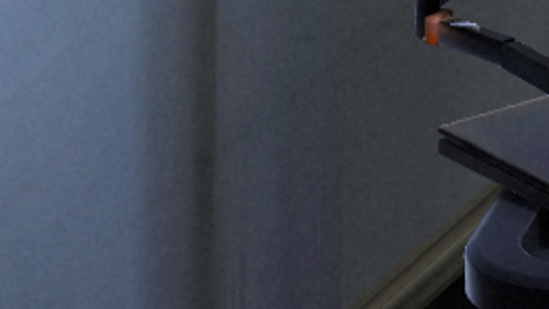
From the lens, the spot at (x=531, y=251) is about 4.0 m away.
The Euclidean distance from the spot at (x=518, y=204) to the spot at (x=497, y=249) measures 0.1 m.
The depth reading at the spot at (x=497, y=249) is 4.0 m.
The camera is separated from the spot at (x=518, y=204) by 4.1 m.
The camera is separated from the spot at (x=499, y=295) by 4.0 m.
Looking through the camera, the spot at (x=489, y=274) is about 4.0 m away.
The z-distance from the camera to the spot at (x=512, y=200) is 4.1 m.
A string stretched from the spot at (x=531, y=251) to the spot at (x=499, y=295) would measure 0.1 m.
